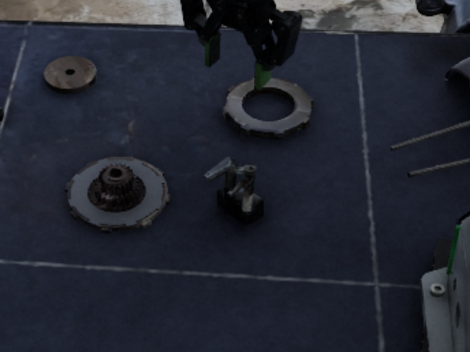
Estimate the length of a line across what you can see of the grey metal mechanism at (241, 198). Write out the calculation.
Physical size ≈ 7.2 cm
Edge pixels: (223, 159), (252, 220)
Apparent size = √((252 − 223)² + (220 − 159)²) = 68 px
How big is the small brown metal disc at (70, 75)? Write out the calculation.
Physical size ≈ 6.6 cm
Edge pixels: (43, 75), (97, 75)
Apparent size = 97 − 43 = 54 px
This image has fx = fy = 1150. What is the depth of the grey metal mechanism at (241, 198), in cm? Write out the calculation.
Distance from the camera = focal length × physical size / apparent size = 1150 × 7.2 / 68 = 121.8 cm
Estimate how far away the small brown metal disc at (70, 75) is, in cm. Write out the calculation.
Distance from the camera = focal length × physical size / apparent size = 1150 × 6.6 / 54 = 140.6 cm
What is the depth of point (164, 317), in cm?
112.7
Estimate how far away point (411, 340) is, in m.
1.087
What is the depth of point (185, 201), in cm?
124.5
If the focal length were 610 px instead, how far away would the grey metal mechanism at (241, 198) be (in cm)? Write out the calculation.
Distance from the camera = focal length × physical size / apparent size = 610 × 7.2 / 68 = 64.6 cm
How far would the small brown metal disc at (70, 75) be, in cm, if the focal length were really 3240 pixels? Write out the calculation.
Distance from the camera = focal length × physical size / apparent size = 3240 × 6.6 / 54 = 396.0 cm
